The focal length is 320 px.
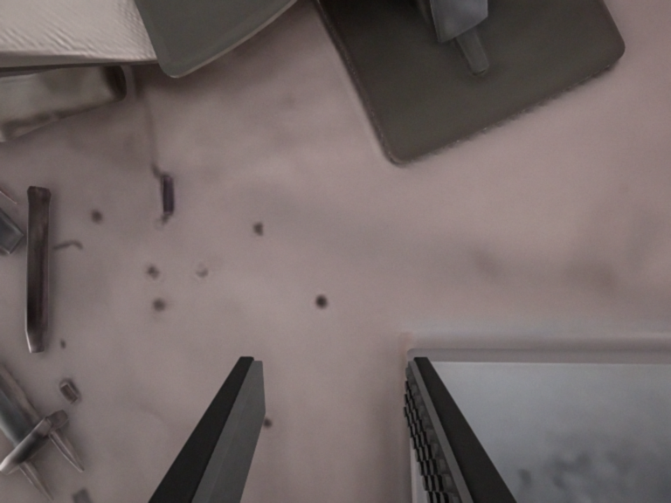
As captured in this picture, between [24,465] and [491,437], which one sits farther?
[24,465]

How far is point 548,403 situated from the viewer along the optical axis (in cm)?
13.3

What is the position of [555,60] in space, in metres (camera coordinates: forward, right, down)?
(0.154, 0.104, -0.091)

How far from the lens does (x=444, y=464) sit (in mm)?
68

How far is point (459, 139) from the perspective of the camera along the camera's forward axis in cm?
15.8

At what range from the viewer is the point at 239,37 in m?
0.119

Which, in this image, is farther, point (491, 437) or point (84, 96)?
point (84, 96)

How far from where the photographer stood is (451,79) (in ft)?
0.523

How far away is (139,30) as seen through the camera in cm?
13.6

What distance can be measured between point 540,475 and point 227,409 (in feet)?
0.436

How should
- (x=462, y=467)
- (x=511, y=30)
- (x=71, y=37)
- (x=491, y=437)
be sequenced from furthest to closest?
(x=511, y=30) → (x=491, y=437) → (x=71, y=37) → (x=462, y=467)

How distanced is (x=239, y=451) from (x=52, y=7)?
16.1 centimetres

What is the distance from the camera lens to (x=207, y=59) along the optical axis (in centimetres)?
12.2

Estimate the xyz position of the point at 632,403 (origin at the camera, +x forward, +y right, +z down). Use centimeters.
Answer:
(13.0, 11.9, 6.1)

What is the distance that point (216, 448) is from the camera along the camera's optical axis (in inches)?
2.77

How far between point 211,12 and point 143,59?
3.5 cm

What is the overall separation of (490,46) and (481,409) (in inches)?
6.61

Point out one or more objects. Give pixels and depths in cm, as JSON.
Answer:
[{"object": "thin dark brown rod", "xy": [34, 326], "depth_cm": 17.6}]
